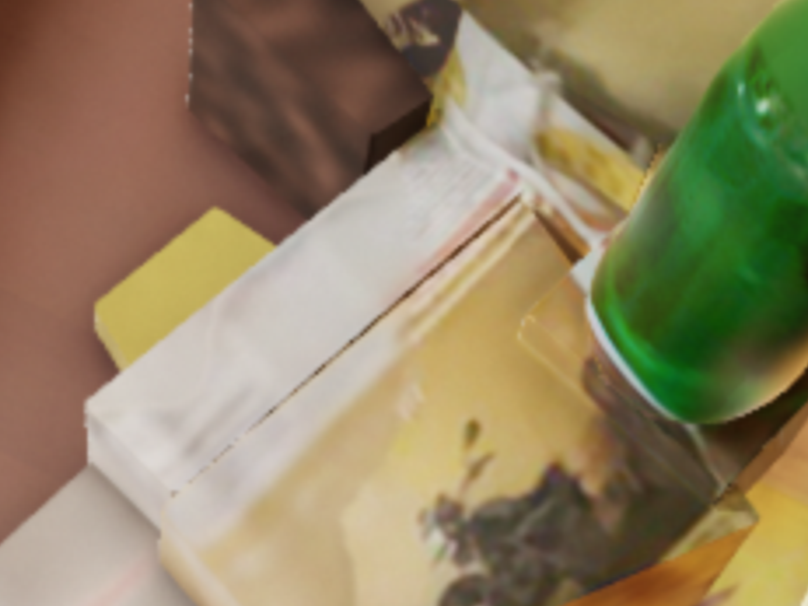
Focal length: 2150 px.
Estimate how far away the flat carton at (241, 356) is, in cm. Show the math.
Physical size ≈ 17.1 cm
Endpoints: (108, 477), (466, 154)
Apparent size = √((466 - 108)² + (477 - 154)²) = 482 px
Distance = focal length · physical size / apparent size = 2150 · 17.1 / 482 = 76.3 cm
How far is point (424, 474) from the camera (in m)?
0.714
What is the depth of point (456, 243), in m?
0.751
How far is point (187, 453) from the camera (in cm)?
71.2
